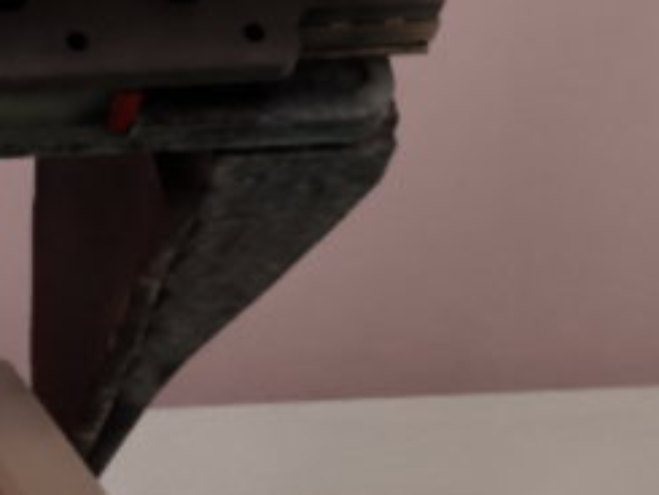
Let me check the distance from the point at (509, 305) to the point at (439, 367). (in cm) 1.7 centimetres
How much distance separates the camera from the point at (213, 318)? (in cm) 56.0 centimetres
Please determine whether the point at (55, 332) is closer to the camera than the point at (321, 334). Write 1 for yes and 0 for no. 1
